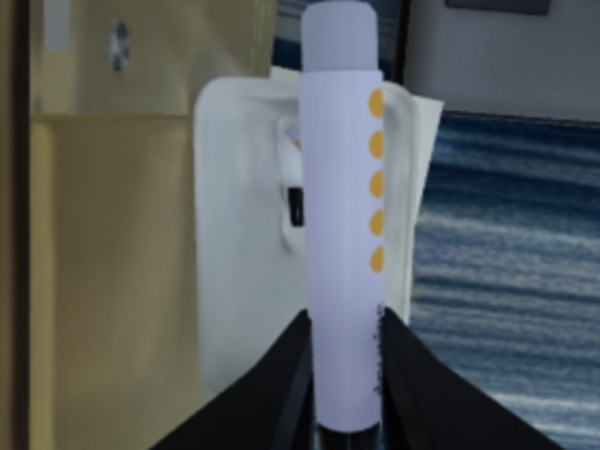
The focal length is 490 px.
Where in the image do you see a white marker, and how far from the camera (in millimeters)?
(327, 163), 92 millimeters

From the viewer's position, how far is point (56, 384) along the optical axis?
182mm

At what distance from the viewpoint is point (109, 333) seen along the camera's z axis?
0.230 metres

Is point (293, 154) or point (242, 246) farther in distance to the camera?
point (293, 154)

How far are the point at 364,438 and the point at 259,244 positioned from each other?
35.9cm

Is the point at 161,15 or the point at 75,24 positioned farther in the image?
the point at 161,15

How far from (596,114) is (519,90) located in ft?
0.438

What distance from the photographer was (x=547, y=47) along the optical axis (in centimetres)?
68.0

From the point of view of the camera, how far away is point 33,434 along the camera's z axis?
170 millimetres

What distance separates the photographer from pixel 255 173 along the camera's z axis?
0.446 metres

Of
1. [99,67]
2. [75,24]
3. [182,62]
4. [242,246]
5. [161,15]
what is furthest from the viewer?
[242,246]

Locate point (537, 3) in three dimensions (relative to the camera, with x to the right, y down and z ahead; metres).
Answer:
(0.336, -0.312, 0.661)

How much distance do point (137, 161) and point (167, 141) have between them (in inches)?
1.90

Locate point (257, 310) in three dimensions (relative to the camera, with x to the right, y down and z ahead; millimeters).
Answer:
(-36, 78, 447)

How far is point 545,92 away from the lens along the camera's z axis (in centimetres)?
69.4

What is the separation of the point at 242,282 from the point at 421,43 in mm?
471

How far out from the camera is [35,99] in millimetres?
150

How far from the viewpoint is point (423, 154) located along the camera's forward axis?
0.519 m
